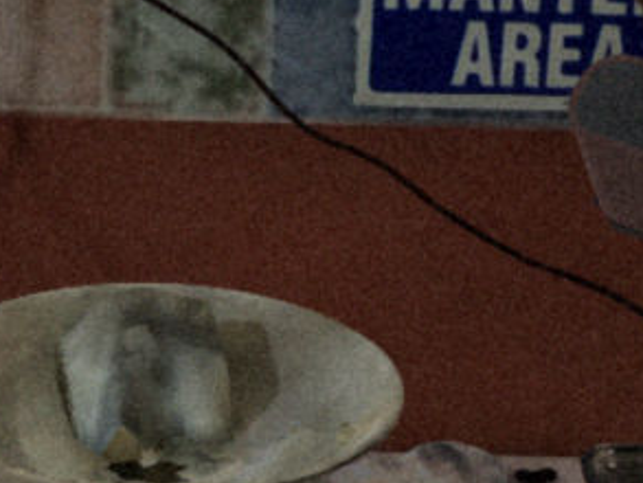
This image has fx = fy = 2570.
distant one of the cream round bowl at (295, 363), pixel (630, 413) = Pixel (630, 413).
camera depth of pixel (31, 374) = 4 ft.
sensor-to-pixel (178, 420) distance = 4 ft.
